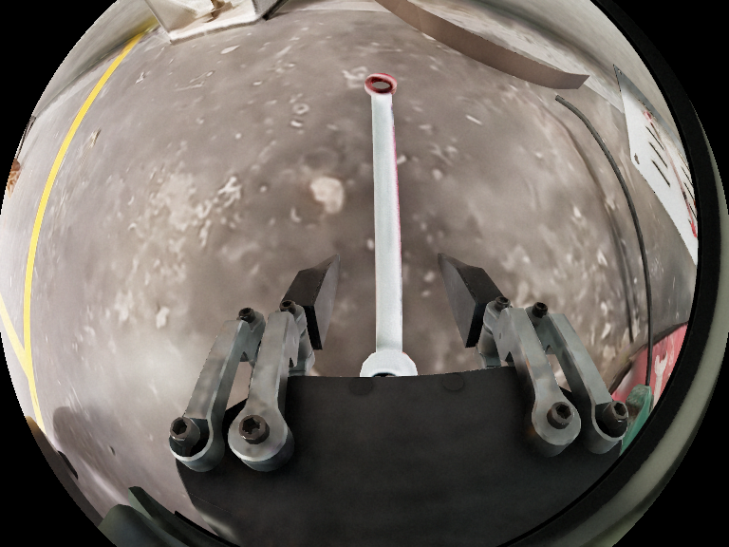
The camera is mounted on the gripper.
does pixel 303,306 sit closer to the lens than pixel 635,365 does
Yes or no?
Yes.

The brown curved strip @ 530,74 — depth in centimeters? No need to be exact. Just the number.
15

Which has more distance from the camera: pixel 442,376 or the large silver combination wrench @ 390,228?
large silver combination wrench @ 390,228

